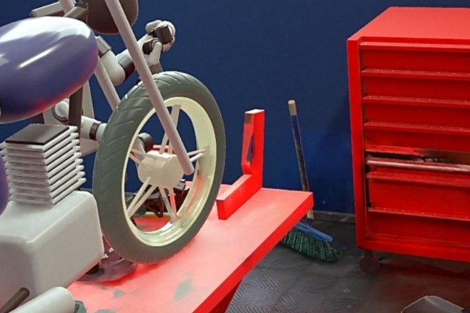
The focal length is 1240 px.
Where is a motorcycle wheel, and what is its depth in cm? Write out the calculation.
Pixel: (206, 124)
Edges: (135, 262), (182, 72)
Size in the image = sqrt((182 - 135)^2 + (262 - 72)^2) = 196 px
Physical size: about 58.1 cm
Distance from the camera = focal length * physical size / size in the image = 1240 * 58.1 / 196 = 367.6 cm
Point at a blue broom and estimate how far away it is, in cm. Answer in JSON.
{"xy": [318, 245], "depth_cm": 519.3}
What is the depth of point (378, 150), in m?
4.734
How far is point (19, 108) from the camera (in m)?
2.919
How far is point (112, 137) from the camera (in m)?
3.525
